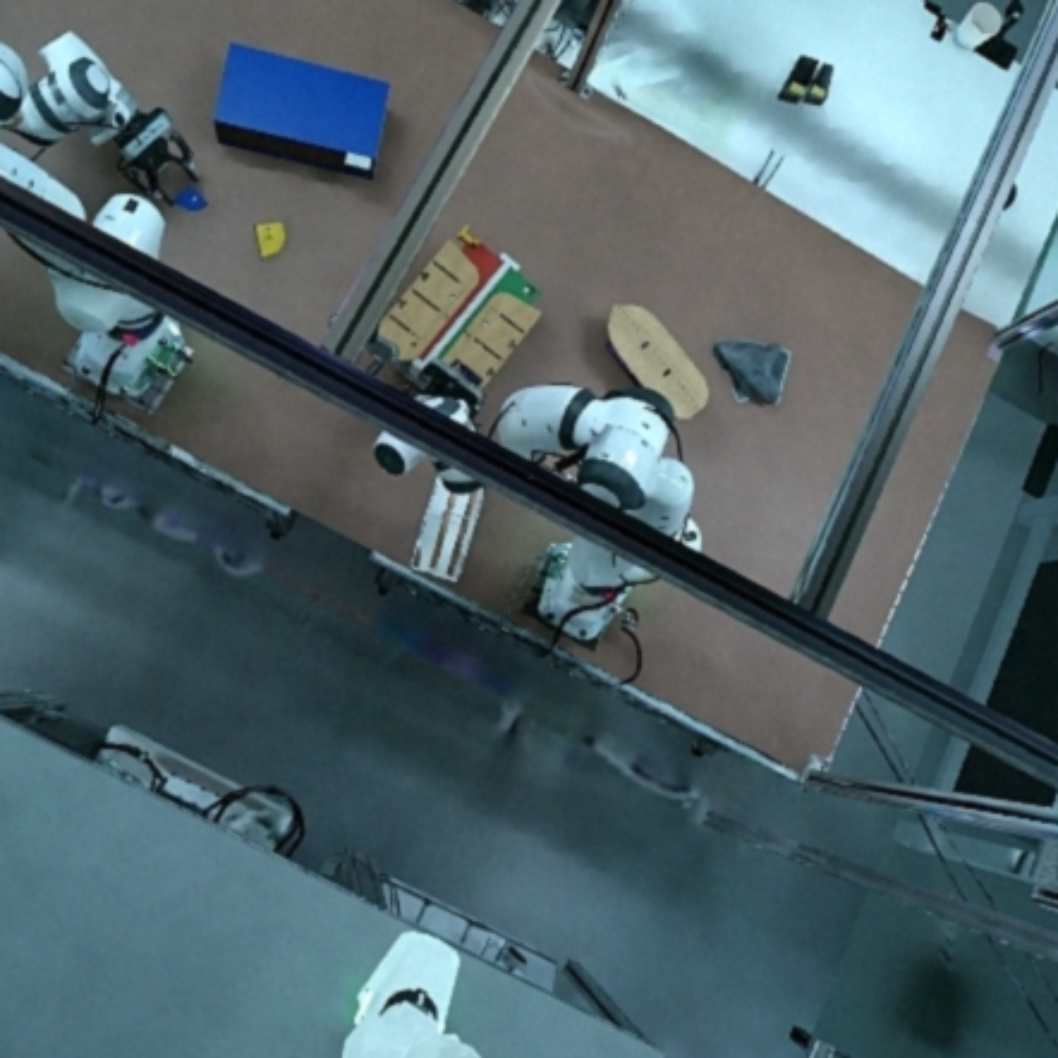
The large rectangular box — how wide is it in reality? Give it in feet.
0.7ft

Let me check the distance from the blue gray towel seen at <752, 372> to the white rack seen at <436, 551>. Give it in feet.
2.8ft

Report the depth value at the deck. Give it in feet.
8.0ft

